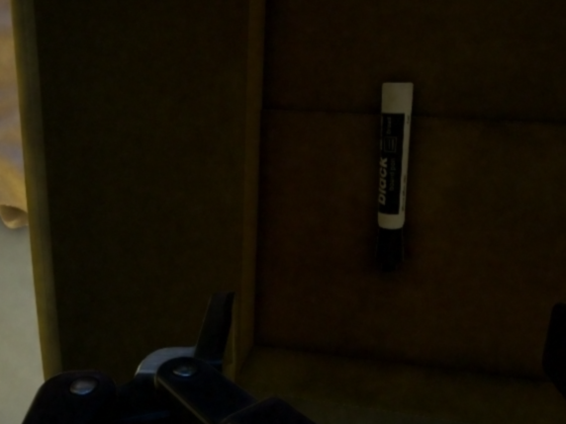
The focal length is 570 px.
The z-distance from the camera to the marker at (396, 143) is 35.7 centimeters.
The direct distance between the marker at (396, 143) and the point at (327, 220) works out to 7.3 centimeters.
The range from the camera to the point at (359, 73) is 37.1 centimeters.
The direct distance between the point at (382, 300) and the point at (548, 18) works out to 20.4 centimeters.
Between the point at (514, 141) and the point at (505, 63), the distance is 4.8 centimeters.
